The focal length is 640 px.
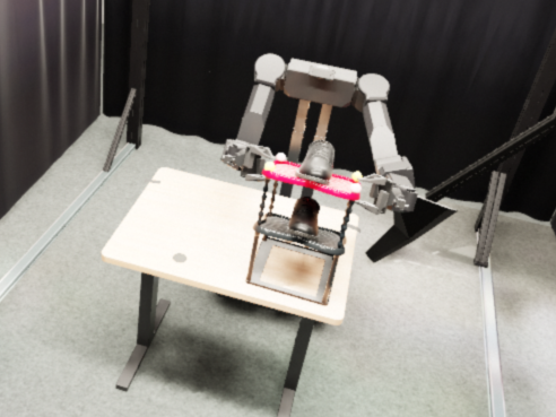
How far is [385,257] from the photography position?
11.389 feet

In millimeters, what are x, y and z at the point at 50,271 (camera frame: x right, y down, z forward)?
(-1058, 295, 2927)

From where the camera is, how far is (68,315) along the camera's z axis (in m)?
2.729

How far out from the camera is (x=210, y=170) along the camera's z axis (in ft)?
12.757

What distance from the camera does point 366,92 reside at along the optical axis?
2.429 metres

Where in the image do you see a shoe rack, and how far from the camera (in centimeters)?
(327,245), 196.8 centimeters

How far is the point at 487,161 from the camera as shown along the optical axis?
3070 mm

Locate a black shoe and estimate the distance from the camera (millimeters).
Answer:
(302,222), 1935 millimeters

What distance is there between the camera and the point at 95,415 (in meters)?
2.362

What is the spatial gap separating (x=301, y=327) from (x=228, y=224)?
470 millimetres

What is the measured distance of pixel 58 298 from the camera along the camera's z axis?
9.179ft

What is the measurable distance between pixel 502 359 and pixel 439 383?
1.230 feet

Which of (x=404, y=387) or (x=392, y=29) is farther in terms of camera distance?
(x=392, y=29)

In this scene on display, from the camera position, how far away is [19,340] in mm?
2571

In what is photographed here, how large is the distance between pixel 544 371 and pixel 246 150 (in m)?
1.829

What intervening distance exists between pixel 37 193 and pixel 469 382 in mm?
2322

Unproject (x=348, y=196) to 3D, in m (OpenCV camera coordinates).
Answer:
(0.191, -0.035, 1.789)

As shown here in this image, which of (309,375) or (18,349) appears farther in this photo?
(309,375)
